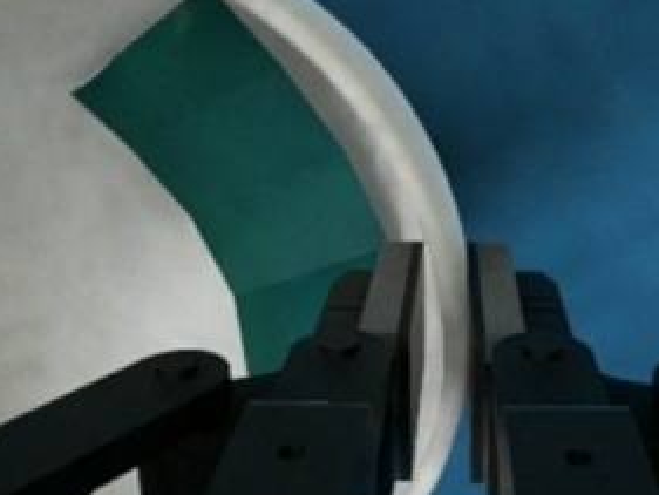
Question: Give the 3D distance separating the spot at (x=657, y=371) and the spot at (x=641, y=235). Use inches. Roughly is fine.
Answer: 4 inches

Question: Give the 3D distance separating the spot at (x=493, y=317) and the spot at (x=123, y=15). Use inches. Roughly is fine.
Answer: 4 inches

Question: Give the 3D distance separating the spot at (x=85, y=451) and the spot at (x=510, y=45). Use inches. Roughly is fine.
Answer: 5 inches

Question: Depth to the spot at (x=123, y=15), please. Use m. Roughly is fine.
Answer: 0.18 meters

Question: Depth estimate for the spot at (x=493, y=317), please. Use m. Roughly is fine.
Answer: 0.13 meters

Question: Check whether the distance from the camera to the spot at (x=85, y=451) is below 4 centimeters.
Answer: No

